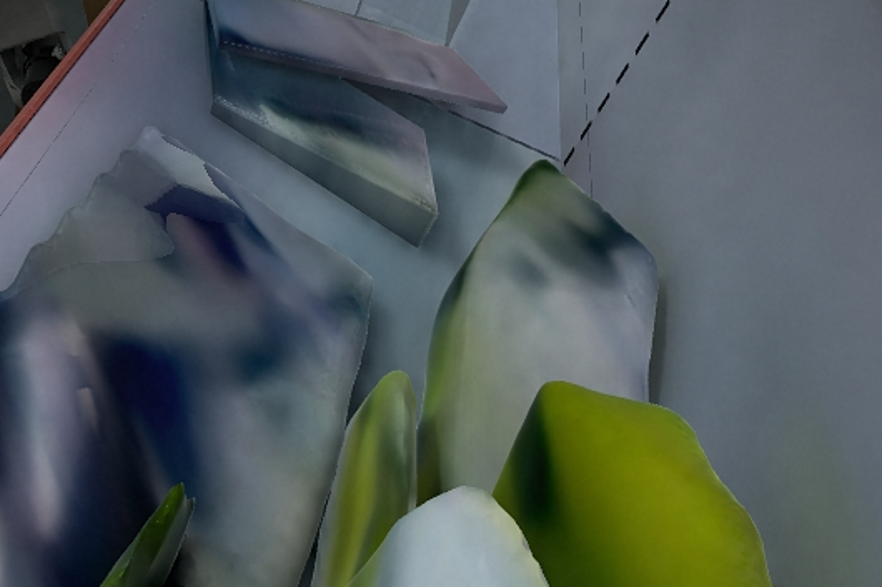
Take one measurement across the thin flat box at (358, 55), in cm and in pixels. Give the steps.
Real span: about 18.3 cm
Opposite edges: (209, 9), (502, 100)
Span in pixels = sqrt((502 - 209)^2 + (100 - 9)^2) = 307 px
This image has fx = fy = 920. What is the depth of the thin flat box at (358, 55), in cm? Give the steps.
Distance = focal length * real span / span in pixels = 920 * 18.3 / 307 = 54.8 cm
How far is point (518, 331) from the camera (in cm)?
39.4
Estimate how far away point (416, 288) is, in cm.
49.9
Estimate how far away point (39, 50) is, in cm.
102.4
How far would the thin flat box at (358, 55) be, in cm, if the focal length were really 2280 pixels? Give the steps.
Distance = focal length * real span / span in pixels = 2280 * 18.3 / 307 = 135.9 cm
